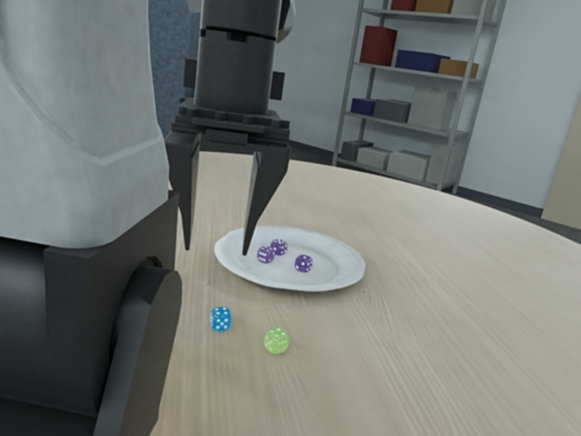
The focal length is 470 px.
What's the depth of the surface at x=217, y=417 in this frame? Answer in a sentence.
The depth of the surface at x=217, y=417 is 281 millimeters.
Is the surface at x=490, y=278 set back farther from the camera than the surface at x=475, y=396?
yes
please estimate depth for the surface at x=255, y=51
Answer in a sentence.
The surface at x=255, y=51 has a depth from the camera of 332 millimeters.
